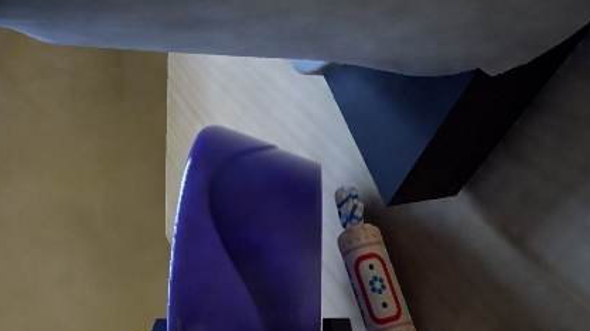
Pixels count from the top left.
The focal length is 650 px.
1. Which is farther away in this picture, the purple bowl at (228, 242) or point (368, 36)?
purple bowl at (228, 242)
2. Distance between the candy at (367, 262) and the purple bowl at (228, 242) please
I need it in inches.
2.3
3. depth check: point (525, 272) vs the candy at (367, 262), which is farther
candy at (367, 262)
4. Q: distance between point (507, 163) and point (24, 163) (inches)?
22.8
